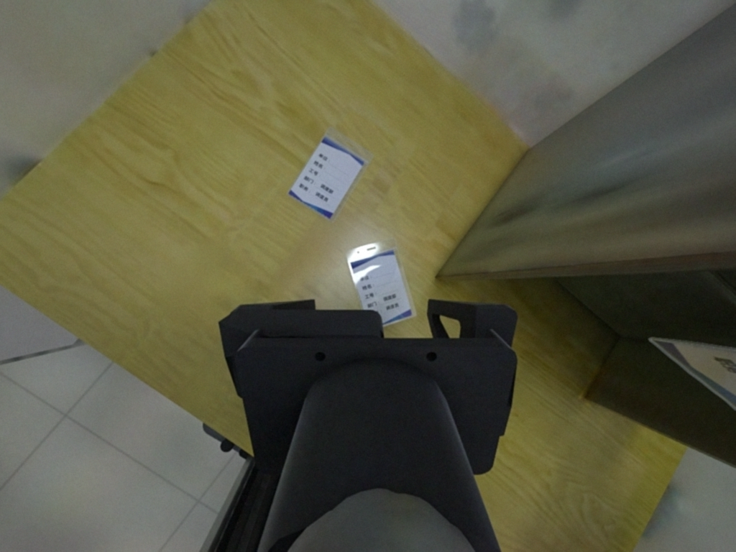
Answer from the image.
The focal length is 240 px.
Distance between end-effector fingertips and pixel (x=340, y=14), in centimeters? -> ~44.7 cm
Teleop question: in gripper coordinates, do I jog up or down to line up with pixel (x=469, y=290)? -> down
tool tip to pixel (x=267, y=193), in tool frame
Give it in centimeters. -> left 14.1 cm, up 8.8 cm, forward 17.6 cm
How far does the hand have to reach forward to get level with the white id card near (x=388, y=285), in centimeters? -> ~15.1 cm
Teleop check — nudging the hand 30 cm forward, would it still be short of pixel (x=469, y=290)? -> no
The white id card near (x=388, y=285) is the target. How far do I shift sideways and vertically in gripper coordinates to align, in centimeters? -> right 2.7 cm, down 3.8 cm
